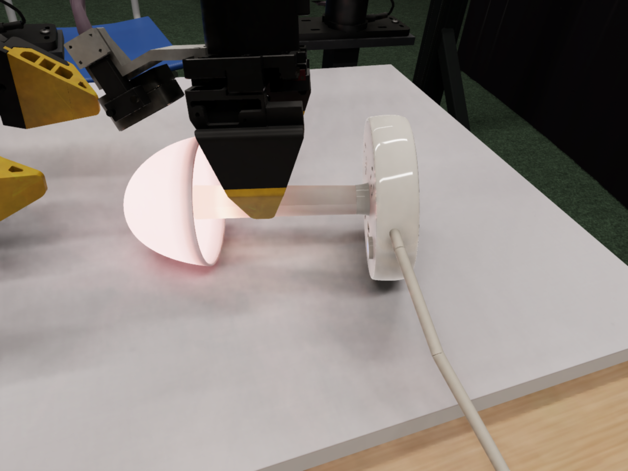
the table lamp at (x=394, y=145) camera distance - 30.2 cm
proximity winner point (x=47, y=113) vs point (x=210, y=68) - point (x=210, y=68)
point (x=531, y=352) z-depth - 33.3 cm
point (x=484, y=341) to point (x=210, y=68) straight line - 24.6 cm
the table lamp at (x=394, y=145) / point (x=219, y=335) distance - 16.4 cm
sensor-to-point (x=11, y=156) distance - 45.3 cm
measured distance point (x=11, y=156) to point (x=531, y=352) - 46.5 cm
